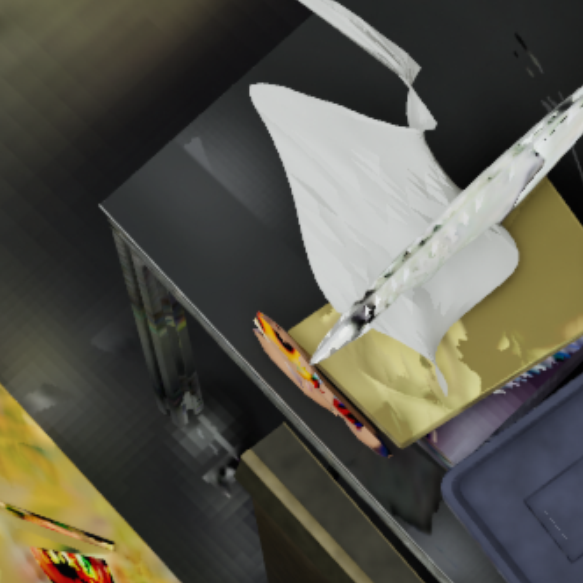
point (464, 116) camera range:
3.76 meters.
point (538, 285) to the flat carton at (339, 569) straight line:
0.45 meters.
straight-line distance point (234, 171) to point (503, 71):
0.36 meters.
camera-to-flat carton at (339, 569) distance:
3.74 meters.
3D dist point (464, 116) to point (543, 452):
0.47 meters.
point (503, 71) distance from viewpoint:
3.78 meters.
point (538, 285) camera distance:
3.58 meters.
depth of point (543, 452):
3.54 meters.
